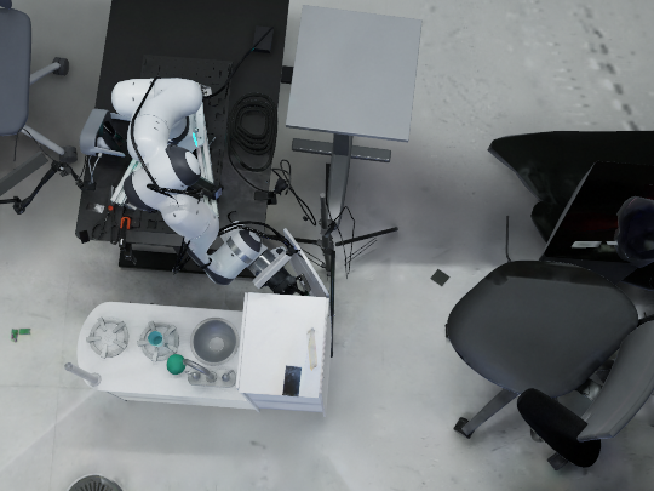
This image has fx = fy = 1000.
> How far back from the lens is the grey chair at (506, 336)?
3.36 m
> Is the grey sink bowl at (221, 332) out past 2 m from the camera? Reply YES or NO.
YES
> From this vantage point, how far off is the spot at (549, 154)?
3.84 m
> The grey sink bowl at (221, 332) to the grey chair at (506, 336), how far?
0.98 m
